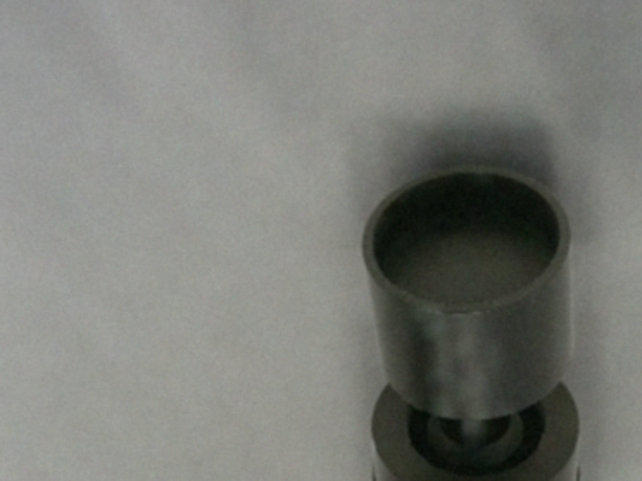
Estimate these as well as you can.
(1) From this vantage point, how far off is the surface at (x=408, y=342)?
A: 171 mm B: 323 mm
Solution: A
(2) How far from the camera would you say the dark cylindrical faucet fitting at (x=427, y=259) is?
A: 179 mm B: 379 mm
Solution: A
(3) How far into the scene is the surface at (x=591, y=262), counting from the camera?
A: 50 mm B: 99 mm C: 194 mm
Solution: C
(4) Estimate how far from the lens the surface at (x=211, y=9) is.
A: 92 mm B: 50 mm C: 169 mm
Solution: C
